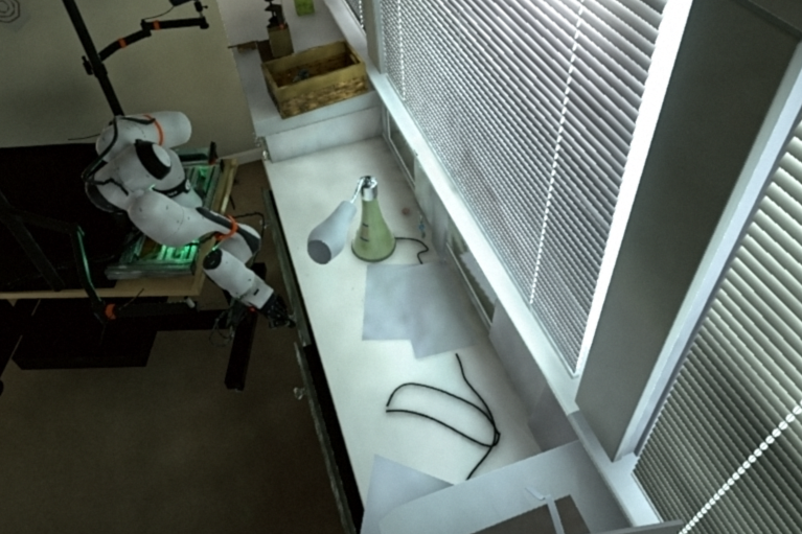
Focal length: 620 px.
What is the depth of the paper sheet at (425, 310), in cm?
173.6
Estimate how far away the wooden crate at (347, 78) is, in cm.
208.7
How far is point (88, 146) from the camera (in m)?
2.099
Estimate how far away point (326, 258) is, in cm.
150.5
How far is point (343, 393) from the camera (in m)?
1.548
